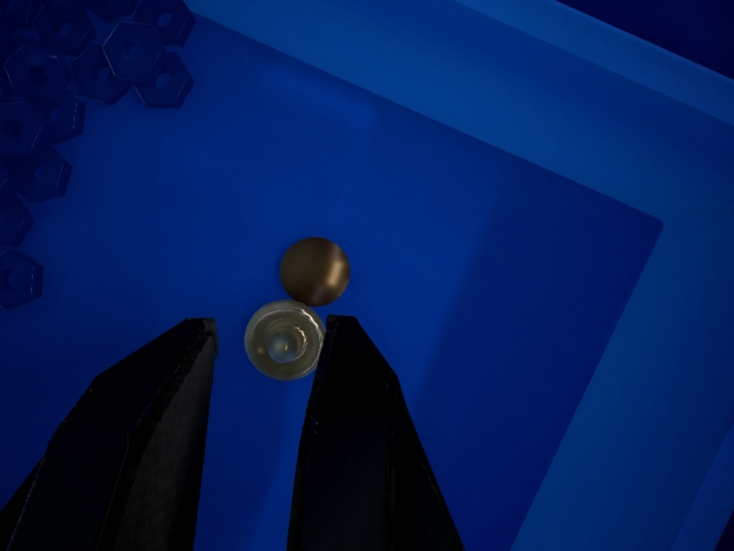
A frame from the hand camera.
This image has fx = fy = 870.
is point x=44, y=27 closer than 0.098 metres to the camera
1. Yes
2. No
2
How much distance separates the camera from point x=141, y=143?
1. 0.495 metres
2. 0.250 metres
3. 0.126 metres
3
